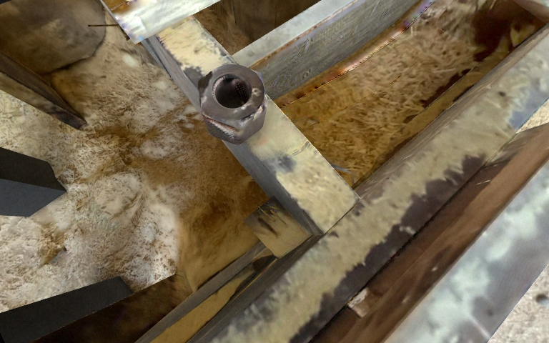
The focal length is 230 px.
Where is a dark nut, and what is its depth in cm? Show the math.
Position in the image: (237, 124)
Edge pixels: (225, 62), (242, 143)
Apparent size = sqrt((242 - 225)**2 + (143 - 62)**2) = 83 px
Actual size ~ 5.3 cm
Depth = focal length * actual size / apparent size = 230 * 5.3 / 83 = 14.7 cm
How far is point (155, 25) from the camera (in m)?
0.185
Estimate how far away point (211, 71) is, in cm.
14.5
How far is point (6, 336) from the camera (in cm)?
39.8
